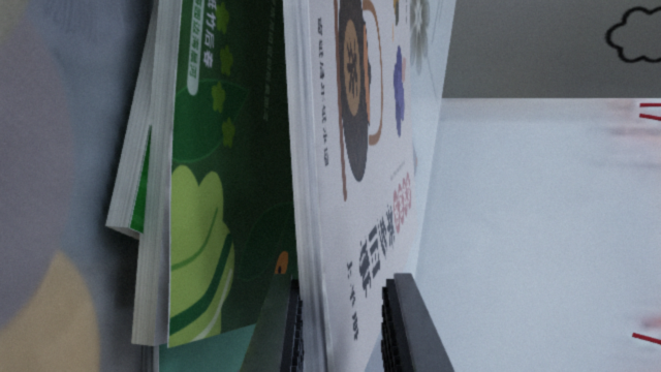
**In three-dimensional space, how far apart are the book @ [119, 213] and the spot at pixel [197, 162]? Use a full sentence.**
Measured in 3D, the distance from the book @ [119, 213] to the spot at pixel [197, 162] is 0.024 meters.

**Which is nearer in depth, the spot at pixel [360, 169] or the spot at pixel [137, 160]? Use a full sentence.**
When the spot at pixel [360, 169] and the spot at pixel [137, 160] are compared by distance to the camera, the closer is the spot at pixel [137, 160].

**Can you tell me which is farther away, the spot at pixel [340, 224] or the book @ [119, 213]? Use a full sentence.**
Between the book @ [119, 213] and the spot at pixel [340, 224], the one that lies farther from the camera is the spot at pixel [340, 224].

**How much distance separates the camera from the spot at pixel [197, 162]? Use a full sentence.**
Looking through the camera, the spot at pixel [197, 162] is about 0.179 meters away.

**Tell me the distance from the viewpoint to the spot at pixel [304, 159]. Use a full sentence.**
The spot at pixel [304, 159] appears at a camera distance of 0.171 meters.

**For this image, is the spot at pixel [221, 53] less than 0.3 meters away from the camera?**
Yes.

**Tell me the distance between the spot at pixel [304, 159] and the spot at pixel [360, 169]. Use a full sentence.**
The distance of the spot at pixel [304, 159] from the spot at pixel [360, 169] is about 0.063 meters.

